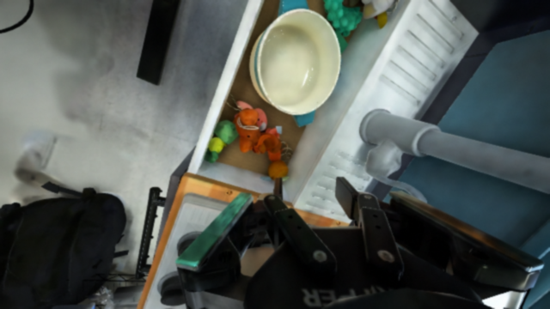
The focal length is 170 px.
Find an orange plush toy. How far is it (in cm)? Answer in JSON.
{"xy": [263, 142], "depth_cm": 24.8}
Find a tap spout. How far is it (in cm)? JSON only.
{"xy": [471, 158], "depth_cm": 13.4}
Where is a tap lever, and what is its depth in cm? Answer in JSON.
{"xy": [416, 195], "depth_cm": 16.2}
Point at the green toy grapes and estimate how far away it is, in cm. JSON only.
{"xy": [343, 22], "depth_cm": 24.9}
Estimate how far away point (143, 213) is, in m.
0.83
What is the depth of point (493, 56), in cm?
17.6
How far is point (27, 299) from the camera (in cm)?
68.6
